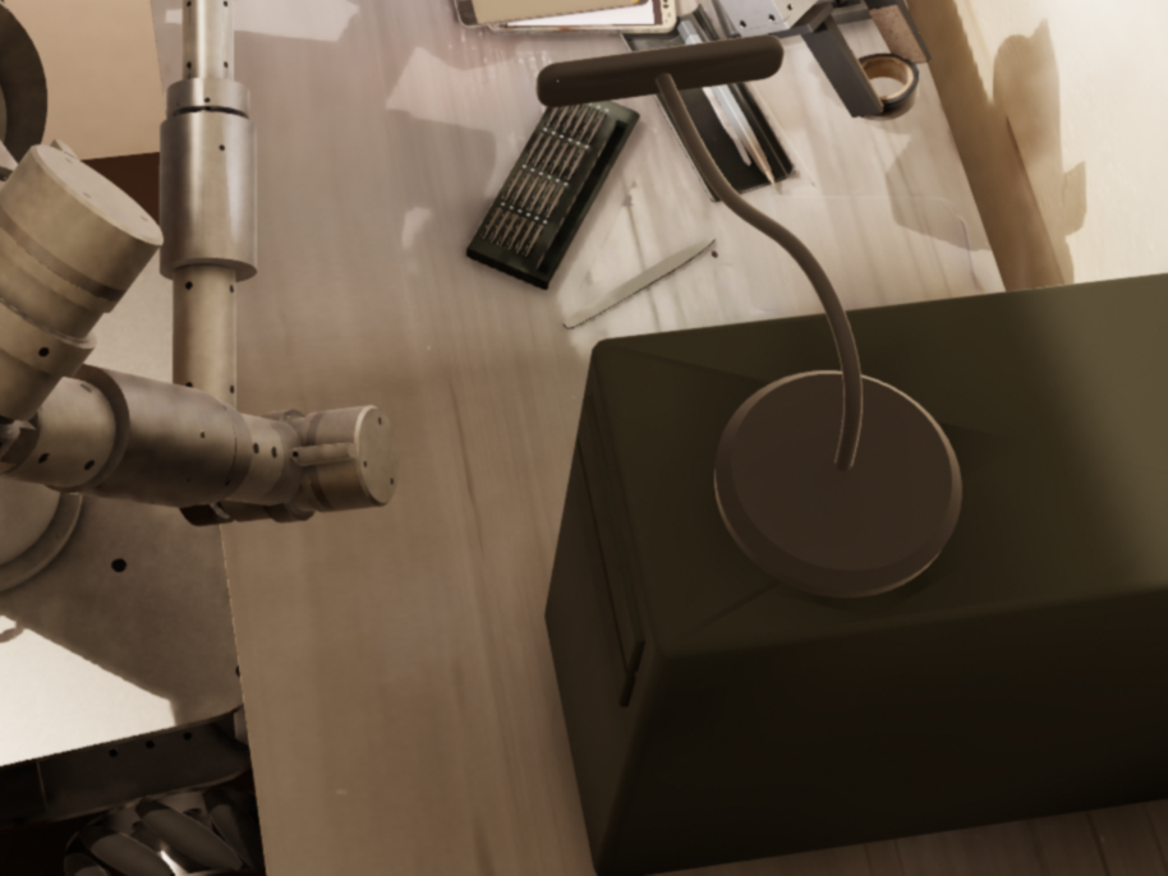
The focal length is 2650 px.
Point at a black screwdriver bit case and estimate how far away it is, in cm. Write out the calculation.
Pixel: (553, 215)
Endpoints: (515, 164), (592, 206)
Span in the image = sqrt((592 - 515)**2 + (206 - 164)**2) = 88 px
True span ~ 6.2 cm
Distance from the camera = focal length * true span / span in the image = 2650 * 6.2 / 88 = 186.7 cm
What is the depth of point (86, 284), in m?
1.196
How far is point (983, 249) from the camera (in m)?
1.843
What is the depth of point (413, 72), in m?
1.887
